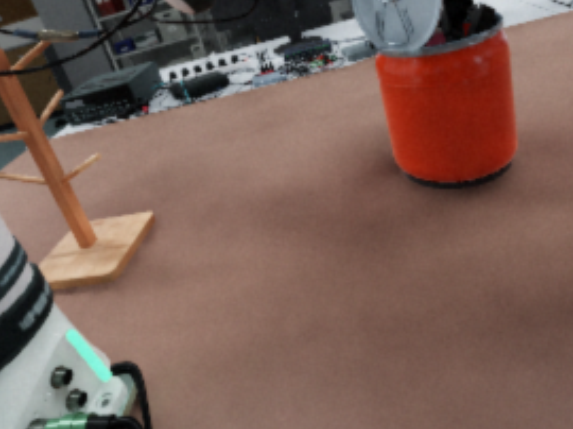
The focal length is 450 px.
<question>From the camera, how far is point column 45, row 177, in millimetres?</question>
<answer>669 mm.</answer>
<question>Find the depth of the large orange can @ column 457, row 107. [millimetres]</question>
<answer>548 mm.</answer>
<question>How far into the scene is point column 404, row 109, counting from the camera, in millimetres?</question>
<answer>584 mm.</answer>
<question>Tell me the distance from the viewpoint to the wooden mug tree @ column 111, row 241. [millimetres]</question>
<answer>742 mm.</answer>
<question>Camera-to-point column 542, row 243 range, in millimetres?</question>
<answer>511 mm.</answer>
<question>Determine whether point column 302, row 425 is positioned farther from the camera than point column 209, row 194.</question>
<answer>No.</answer>
